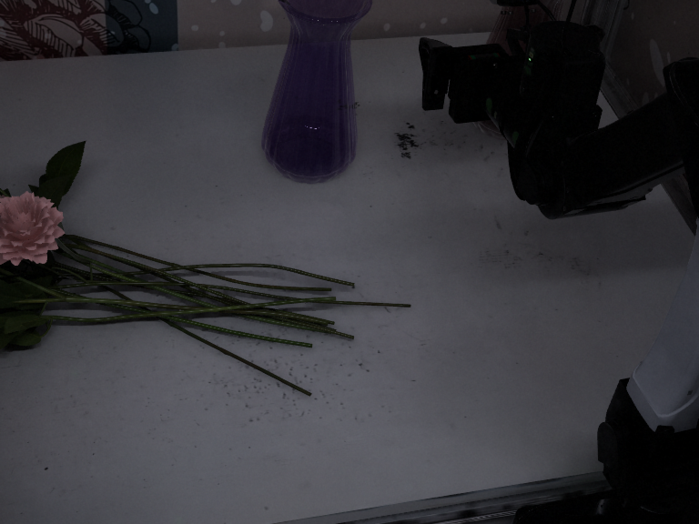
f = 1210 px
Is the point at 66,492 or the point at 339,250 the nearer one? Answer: the point at 66,492
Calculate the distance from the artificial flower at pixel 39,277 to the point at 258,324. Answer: 8.4 inches
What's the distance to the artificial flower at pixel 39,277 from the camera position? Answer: 45.2 inches
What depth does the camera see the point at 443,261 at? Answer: 50.3 inches
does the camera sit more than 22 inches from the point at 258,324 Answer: yes
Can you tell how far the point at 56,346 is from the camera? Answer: 44.8 inches
